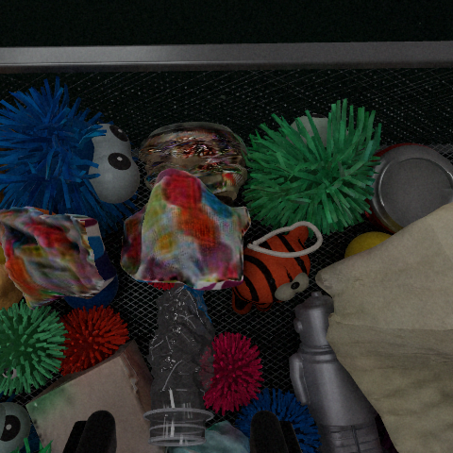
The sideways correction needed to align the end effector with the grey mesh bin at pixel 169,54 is 0.7 cm left.
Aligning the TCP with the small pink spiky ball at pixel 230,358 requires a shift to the right.
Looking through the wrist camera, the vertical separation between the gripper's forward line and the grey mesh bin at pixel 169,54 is 13.2 cm up.
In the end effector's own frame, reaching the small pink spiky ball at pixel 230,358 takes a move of 2.3 cm right, 1.4 cm down and 5.7 cm forward.
